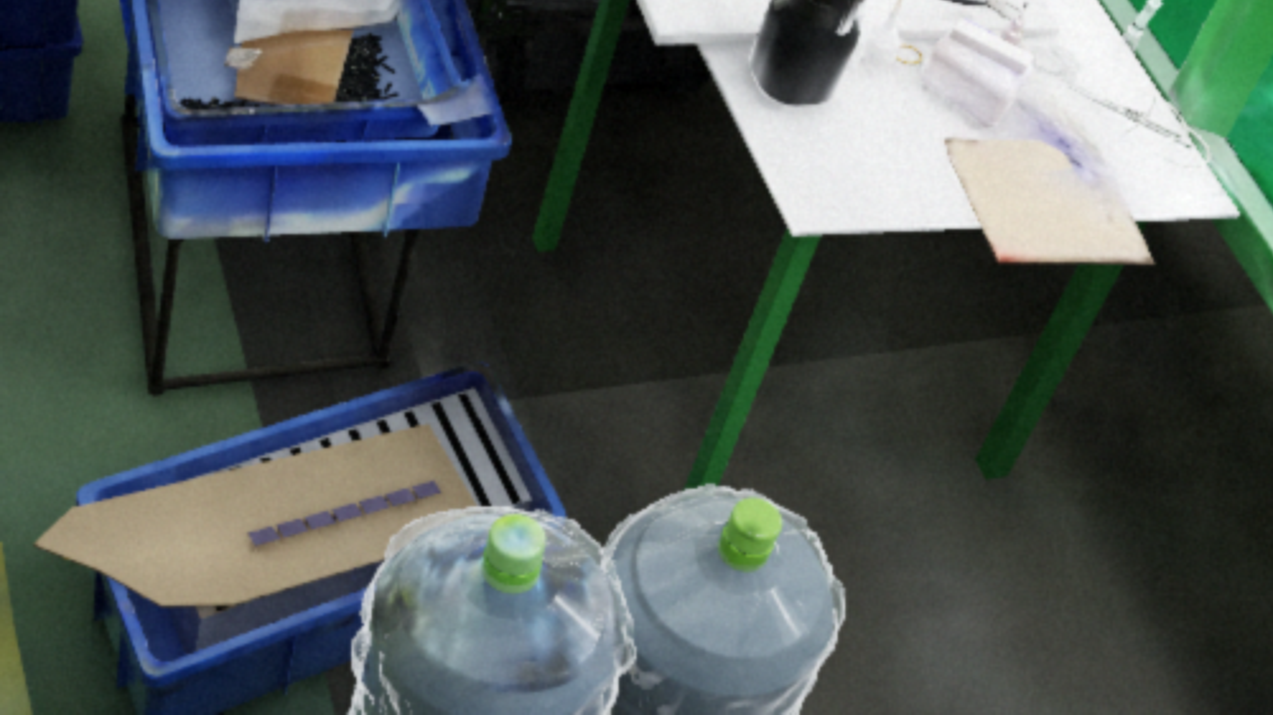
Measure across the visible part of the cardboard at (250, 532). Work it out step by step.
Real span ~ 46.6 cm
Edge pixels: (96, 569), (463, 483)
Apparent span = sqrt((463 - 96)**2 + (569 - 483)**2) = 377 px
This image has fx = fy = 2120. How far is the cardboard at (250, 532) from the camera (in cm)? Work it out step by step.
Distance = focal length * real span / apparent span = 2120 * 46.6 / 377 = 262.0 cm
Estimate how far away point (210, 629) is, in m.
2.520
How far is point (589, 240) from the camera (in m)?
3.296
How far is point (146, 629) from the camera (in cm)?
259.5
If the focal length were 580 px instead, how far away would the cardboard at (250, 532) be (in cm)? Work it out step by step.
Distance = focal length * real span / apparent span = 580 * 46.6 / 377 = 71.7 cm
